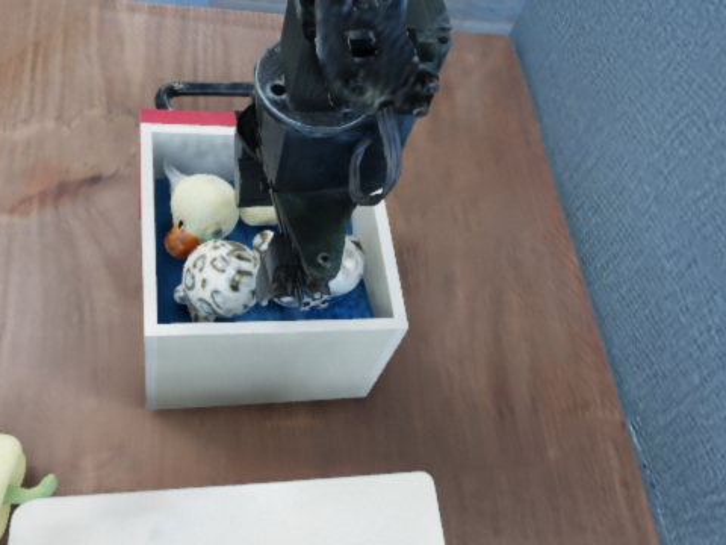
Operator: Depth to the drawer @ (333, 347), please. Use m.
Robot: 0.361 metres, roughly.
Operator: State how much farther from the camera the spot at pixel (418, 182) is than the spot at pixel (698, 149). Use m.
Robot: My estimate is 0.109 metres.
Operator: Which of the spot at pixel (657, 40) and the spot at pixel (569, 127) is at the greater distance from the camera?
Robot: The farther one is the spot at pixel (569, 127).
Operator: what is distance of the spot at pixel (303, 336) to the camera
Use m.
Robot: Depth: 0.346 metres.
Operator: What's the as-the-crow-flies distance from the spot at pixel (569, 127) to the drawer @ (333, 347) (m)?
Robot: Somewhere around 0.257 metres.
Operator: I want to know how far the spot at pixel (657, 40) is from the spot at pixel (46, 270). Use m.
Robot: Around 0.354 metres, point to point.
